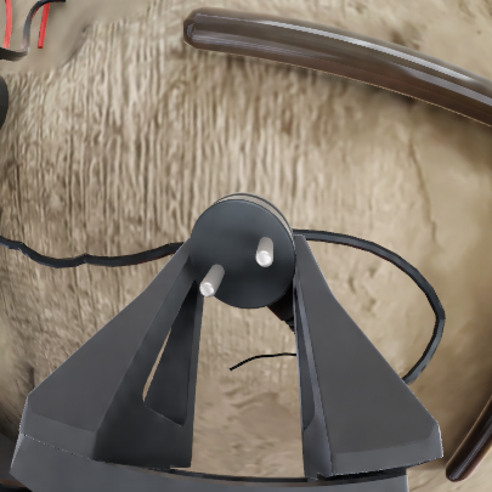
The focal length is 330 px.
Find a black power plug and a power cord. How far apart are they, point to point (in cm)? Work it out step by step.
Black power plug: at (246, 269), depth ≈ 9.3 cm
Power cord: at (82, 260), depth ≈ 15.9 cm
Gap in the image plane ≈ 10.2 cm
Depth gap = 15.9 - 9.3 = 6.6 cm
Straight-line distance = √(gap in the image plane² + depth gap²) = √(10.2² + 6.6²) = 12.1 cm
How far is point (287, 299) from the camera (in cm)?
11.3
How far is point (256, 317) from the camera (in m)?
0.228
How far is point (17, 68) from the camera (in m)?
0.210
